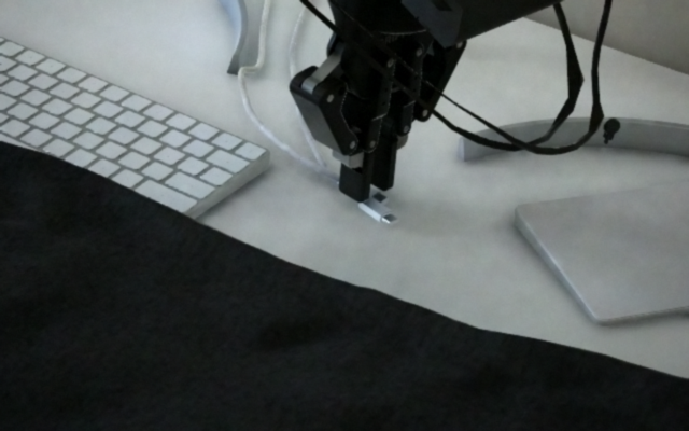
Do you think the monitor stand located at <238, 15> or pixel <335, 268> is closer to the camera?
pixel <335, 268>
Is it more than 30 inches from the camera to pixel <94, 54>? Write 1 for yes and 0 for no.
1
Let me know whether pixel <664, 112> is farther from the camera than 100 inches. Write 1 for yes and 0 for no.
0
Of the two, pixel <186, 3> and pixel <493, 270>, which is closest to the camera?
pixel <493, 270>
Can you tell how far pixel <550, 329> is from the camera? Answer in inches. Roughly is fine.
about 40 inches
If I drew a straight line from the monitor stand located at <238, 15> to pixel <664, 112>, how long would it be? Answer in inches. Roughly is fine.
about 13 inches
Along the viewing direction, how far away is pixel <610, 323>? Answer in inches. Roughly is fine.
about 40 inches
